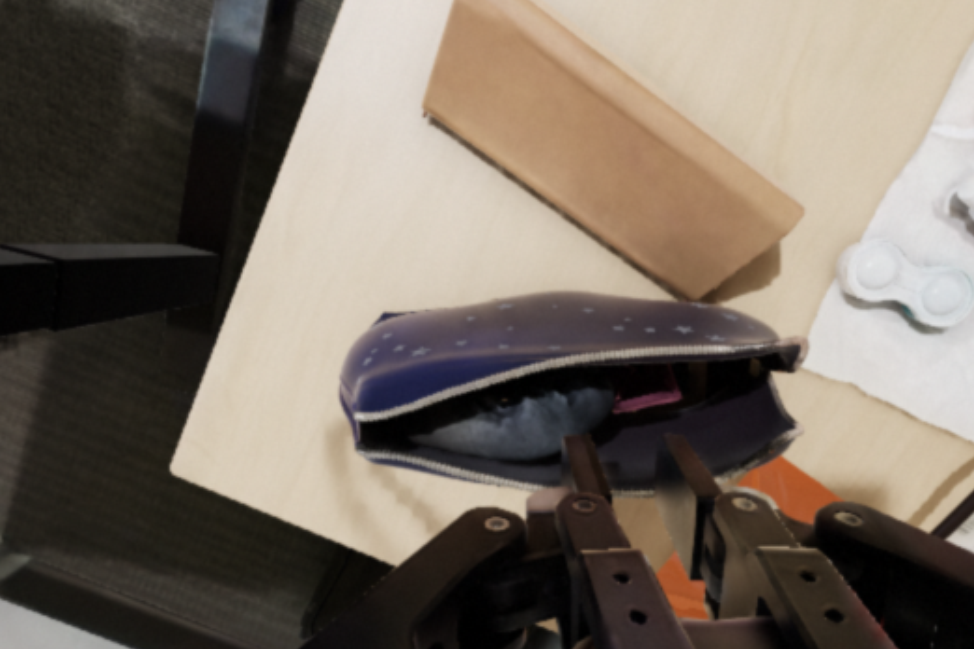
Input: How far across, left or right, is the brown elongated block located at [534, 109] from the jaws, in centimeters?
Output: The side-to-side move that centers the gripper on the brown elongated block located at [534, 109] is 2.0 centimeters to the left.
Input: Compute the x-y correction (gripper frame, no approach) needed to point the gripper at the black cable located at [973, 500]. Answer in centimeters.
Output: The alignment correction needed for the black cable located at [973, 500] in the gripper frame is 18.0 centimeters to the right and 6.0 centimeters down.
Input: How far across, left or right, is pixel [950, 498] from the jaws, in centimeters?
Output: The side-to-side move that centers the gripper on pixel [950, 498] is 21.2 centimeters to the right.
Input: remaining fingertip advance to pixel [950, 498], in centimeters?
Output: Measured along the approach axis, the fingertips are short of pixel [950, 498] by 13.8 centimeters.
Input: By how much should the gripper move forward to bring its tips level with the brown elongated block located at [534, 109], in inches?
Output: Only counting the approach direction, the brown elongated block located at [534, 109] is forward of the fingertip plane by 4.5 inches.
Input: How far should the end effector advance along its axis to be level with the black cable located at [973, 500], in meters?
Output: Projected onto the approach axis, the distance from the fingertips to the black cable located at [973, 500] comes to 0.087 meters.
